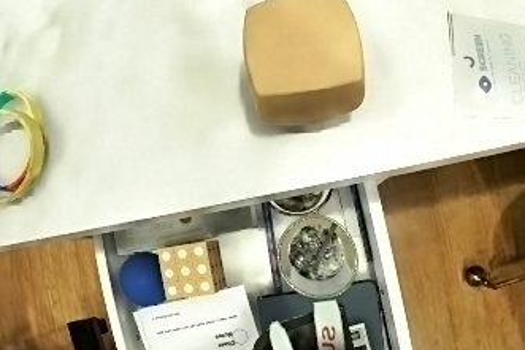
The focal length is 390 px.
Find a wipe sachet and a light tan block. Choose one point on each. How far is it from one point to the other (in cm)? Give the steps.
Wipe sachet: pixel (498, 75), depth ≈ 20.6 cm
Light tan block: pixel (298, 62), depth ≈ 15.1 cm
Gap across the image ≈ 11.7 cm
Depth gap = 20.6 - 15.1 = 5.5 cm
Total distance = √(gap across the image² + depth gap²) = √(11.7² + 5.5²) = 12.9 cm
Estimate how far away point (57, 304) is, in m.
0.90
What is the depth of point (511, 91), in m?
0.20
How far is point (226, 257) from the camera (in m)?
0.44
